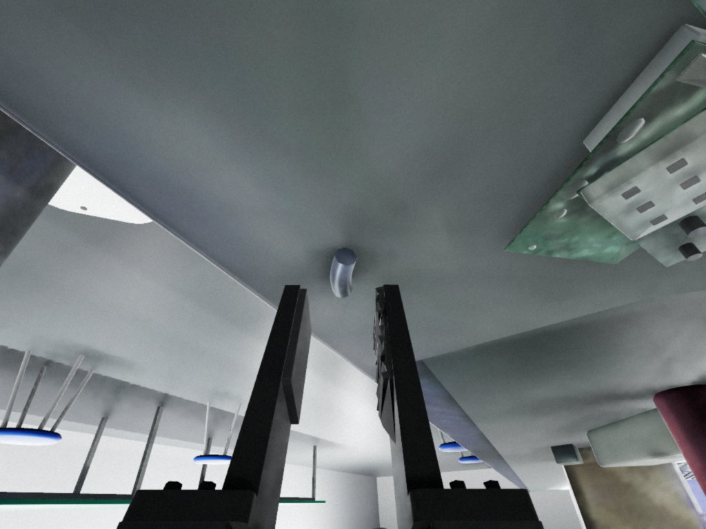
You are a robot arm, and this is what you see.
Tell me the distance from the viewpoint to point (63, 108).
~9.3 cm.
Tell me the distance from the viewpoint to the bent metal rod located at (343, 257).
~14.1 cm.
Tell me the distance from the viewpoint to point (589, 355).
~27.2 cm.
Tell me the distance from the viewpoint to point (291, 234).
~13.8 cm.
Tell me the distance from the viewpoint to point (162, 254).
~129.4 cm.
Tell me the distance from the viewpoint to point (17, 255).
~126.9 cm.
